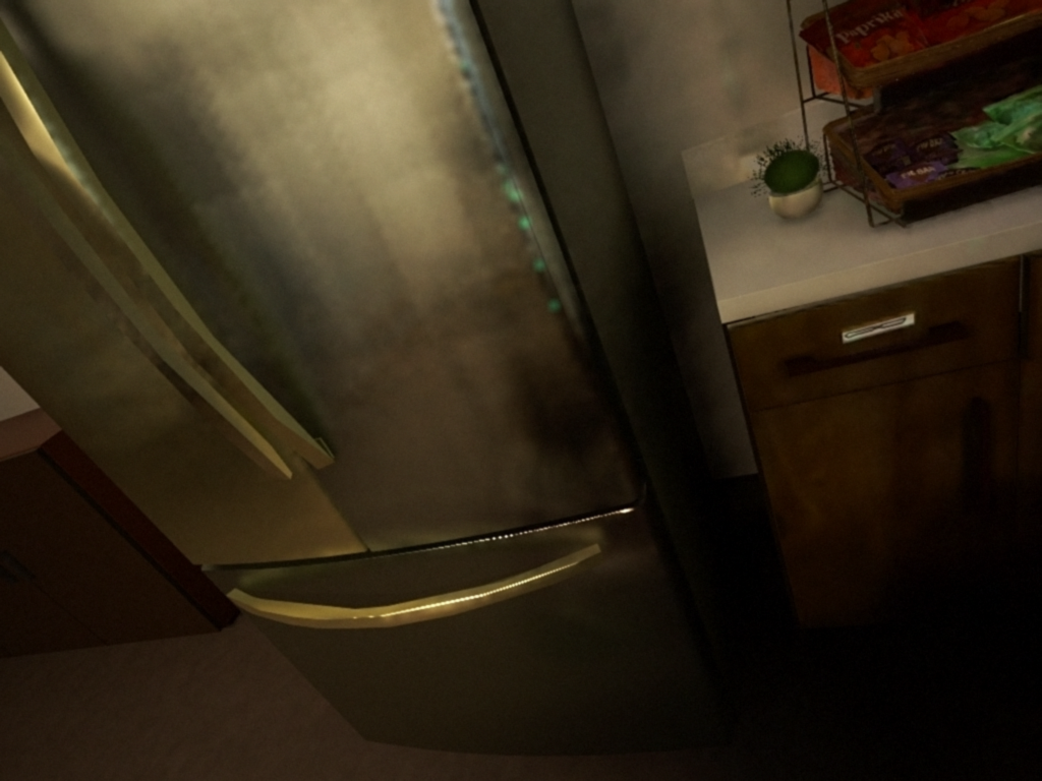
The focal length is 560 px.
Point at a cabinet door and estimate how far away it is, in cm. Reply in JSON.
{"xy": [855, 511], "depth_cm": 95.9}
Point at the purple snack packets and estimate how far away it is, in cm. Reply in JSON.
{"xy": [908, 176], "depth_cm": 83.1}
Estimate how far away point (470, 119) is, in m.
0.524
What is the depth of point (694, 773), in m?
1.105
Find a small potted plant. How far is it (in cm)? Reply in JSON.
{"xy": [779, 177], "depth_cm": 92.6}
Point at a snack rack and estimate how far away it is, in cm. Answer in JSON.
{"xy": [940, 76], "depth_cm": 71.6}
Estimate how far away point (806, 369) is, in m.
0.796
